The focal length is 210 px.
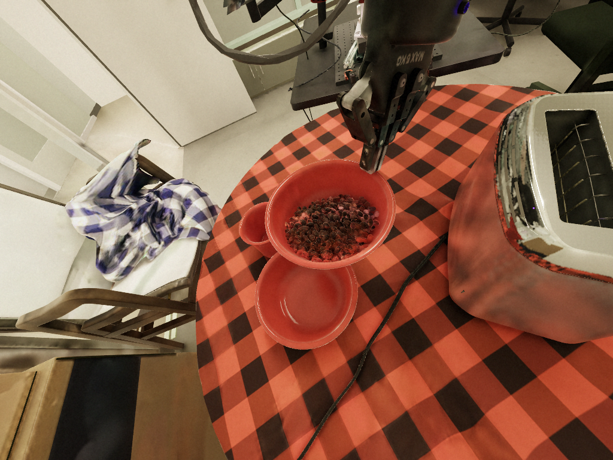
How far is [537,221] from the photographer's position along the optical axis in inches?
6.49

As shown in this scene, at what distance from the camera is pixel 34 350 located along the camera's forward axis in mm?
688

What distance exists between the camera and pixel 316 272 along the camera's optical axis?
37.7cm

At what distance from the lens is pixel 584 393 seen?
23.5 centimetres

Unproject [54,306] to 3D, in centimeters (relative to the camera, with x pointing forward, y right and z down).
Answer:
(48.2, -58.7, 17.9)

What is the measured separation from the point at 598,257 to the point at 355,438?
31.1 cm

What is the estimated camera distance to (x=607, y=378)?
0.24 m

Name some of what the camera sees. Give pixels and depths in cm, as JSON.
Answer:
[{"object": "black power cord", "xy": [443, 238], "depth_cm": 35.5}, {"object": "red bowl", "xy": [331, 176], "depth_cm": 30.9}]

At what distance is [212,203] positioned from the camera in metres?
0.86

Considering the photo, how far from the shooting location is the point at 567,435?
225mm

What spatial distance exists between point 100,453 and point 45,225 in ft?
2.49

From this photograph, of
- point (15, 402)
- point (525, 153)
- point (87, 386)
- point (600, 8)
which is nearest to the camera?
point (525, 153)

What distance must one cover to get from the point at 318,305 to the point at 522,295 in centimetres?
24.8

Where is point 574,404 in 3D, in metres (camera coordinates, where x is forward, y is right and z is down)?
(0.234, 0.302, 0.197)

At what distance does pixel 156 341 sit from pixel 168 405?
0.44 m

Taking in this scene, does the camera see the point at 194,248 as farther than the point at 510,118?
Yes

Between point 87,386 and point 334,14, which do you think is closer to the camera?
point 334,14

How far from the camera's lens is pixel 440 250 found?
35.1cm
